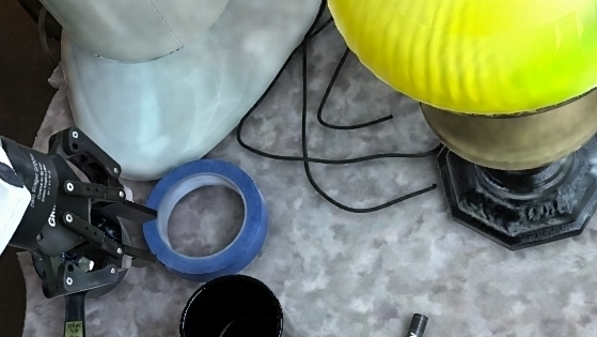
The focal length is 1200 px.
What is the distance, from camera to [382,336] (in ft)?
3.229

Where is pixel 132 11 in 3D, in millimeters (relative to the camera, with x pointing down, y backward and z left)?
(-127, -972, 134)

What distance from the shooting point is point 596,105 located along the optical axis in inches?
32.52

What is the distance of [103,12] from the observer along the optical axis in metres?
0.967

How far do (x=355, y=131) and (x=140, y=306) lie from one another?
0.243 meters

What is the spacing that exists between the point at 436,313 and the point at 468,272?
0.143ft

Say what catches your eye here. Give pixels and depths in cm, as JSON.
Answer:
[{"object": "oil lamp shade", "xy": [497, 39], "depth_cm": 64.0}, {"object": "blue tape roll", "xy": [181, 177], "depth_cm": 104.9}, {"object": "dark measuring cup", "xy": [75, 304], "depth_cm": 100.7}, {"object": "black cord", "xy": [307, 40], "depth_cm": 109.9}]

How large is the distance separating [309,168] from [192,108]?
0.381ft

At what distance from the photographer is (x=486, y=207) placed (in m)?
0.983

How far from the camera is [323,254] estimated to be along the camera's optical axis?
1022mm

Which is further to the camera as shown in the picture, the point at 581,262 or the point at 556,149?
the point at 581,262

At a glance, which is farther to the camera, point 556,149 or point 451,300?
point 451,300

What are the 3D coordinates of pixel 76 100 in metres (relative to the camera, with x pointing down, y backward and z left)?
(-0.063, -1.097, 0.205)

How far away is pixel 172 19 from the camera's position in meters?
1.001

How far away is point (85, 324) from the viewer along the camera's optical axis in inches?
40.92

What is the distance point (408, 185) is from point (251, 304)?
0.169 meters

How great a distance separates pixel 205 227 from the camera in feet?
3.455
